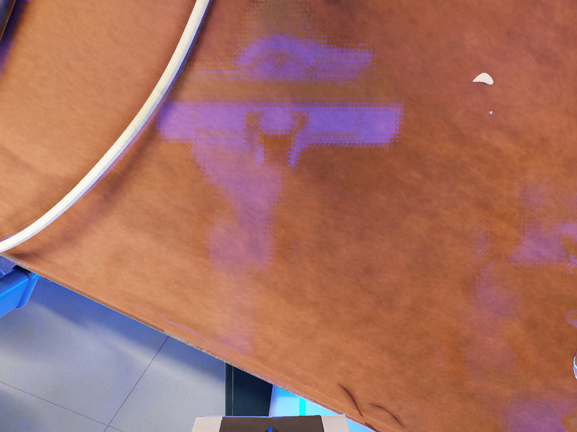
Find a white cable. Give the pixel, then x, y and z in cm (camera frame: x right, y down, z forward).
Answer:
[93,175], at (-7.9, -1.6, 16.5)

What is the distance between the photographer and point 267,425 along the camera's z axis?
0.248ft

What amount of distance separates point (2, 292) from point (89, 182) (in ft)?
1.458

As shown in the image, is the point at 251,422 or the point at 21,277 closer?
the point at 251,422

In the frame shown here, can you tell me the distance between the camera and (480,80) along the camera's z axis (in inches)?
6.51

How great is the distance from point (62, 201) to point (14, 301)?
1.572ft

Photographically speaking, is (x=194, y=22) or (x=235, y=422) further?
(x=194, y=22)

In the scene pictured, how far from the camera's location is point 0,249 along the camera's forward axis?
0.178m

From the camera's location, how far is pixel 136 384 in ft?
3.983

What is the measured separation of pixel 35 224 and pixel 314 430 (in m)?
0.152

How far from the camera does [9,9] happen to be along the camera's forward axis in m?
0.148

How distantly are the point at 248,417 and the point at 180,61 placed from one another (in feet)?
0.423

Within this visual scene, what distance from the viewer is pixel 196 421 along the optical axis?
0.250ft

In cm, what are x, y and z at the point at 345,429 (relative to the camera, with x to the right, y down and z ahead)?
(1.0, 3.9, 7.4)

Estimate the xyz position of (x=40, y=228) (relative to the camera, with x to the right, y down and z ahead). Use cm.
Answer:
(-10.4, 0.5, 17.2)

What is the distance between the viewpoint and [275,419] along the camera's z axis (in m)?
0.078

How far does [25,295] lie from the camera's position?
1.831 ft

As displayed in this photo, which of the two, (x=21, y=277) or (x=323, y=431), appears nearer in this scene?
(x=323, y=431)
